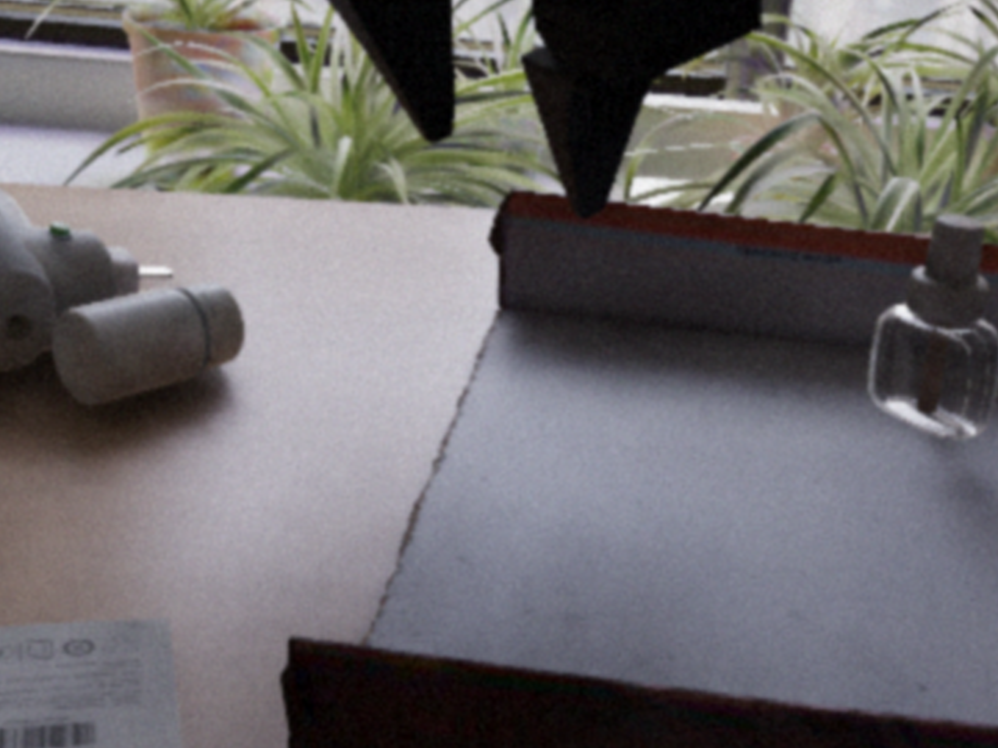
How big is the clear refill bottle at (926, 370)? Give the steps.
True size ≈ 4.6 cm
Opposite edges: (870, 357), (997, 388)
Apparent size = sqrt((997 - 870)^2 + (388 - 357)^2) = 131 px
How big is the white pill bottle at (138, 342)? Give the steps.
True size ≈ 4.9 cm
Opposite edges: (55, 363), (201, 327)
Apparent size = sqrt((201 - 55)^2 + (363 - 327)^2) = 150 px
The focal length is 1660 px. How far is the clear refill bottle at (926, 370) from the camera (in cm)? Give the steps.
Distance from the camera = focal length * true size / apparent size = 1660 * 4.6 / 131 = 58.3 cm
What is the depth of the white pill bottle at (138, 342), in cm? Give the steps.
Distance from the camera = focal length * true size / apparent size = 1660 * 4.9 / 150 = 54.2 cm
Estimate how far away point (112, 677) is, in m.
0.366
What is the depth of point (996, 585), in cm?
48.9
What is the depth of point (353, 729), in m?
0.350
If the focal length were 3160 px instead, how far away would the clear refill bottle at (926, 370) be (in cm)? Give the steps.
Distance from the camera = focal length * true size / apparent size = 3160 * 4.6 / 131 = 111.0 cm
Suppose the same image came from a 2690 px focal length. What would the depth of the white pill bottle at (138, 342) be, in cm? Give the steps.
Distance from the camera = focal length * true size / apparent size = 2690 * 4.9 / 150 = 87.9 cm
